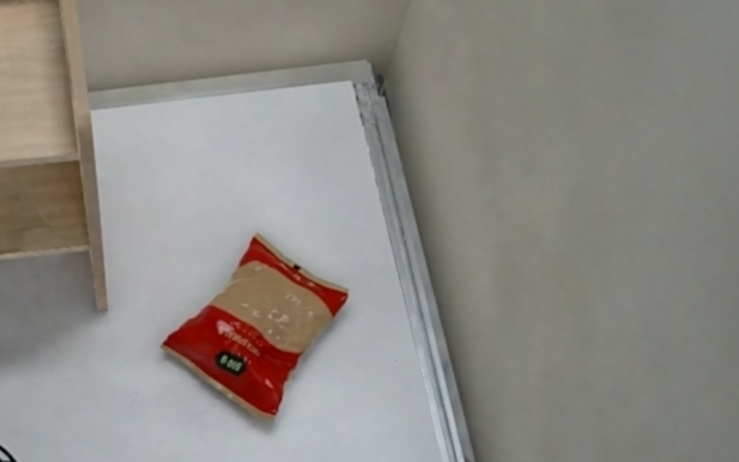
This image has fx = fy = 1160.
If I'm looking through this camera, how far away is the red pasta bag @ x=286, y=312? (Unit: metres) About 1.47 m.
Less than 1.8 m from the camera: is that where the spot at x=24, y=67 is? Yes.
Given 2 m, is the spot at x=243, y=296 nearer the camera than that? Yes.
